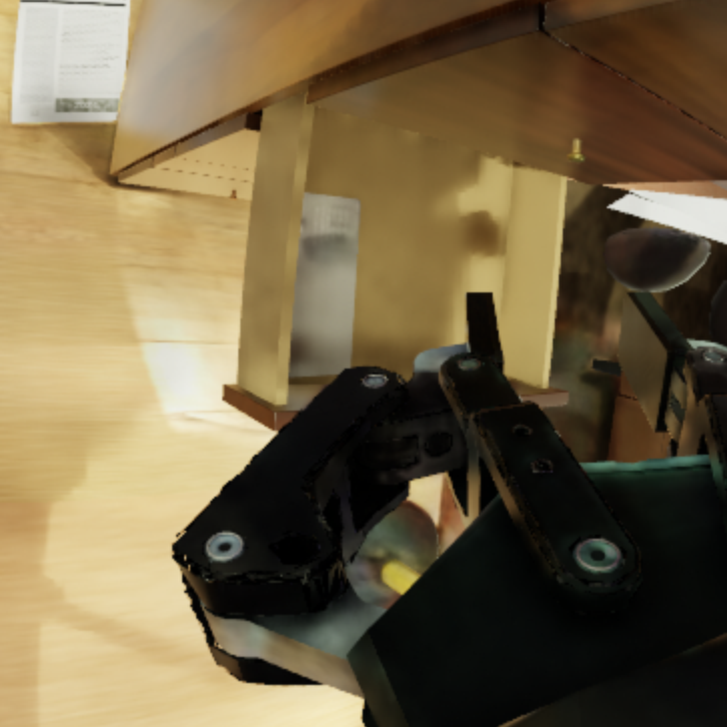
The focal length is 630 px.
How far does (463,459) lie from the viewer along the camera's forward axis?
125mm

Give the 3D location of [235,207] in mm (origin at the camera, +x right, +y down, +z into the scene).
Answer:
(-255, -298, 1190)

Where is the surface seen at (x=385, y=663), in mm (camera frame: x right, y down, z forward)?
(2, 35, 67)

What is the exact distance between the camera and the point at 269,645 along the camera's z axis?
3.22 inches

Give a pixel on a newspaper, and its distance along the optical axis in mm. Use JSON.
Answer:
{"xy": [89, 37], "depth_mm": 959}

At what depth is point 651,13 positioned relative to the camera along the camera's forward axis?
207 millimetres

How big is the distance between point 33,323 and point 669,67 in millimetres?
1058

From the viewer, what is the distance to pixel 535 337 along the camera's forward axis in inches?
26.57

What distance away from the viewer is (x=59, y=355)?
1050 mm

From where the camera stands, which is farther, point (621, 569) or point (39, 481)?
point (39, 481)

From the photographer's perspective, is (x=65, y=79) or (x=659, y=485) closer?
(x=659, y=485)

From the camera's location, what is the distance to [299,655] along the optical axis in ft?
0.260

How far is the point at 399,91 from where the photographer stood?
0.378 metres

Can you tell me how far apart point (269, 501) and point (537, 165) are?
545 millimetres

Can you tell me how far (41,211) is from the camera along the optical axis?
0.987 m

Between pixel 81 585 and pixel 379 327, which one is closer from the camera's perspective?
pixel 379 327

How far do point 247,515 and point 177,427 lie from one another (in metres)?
1.171

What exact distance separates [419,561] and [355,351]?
1048 millimetres
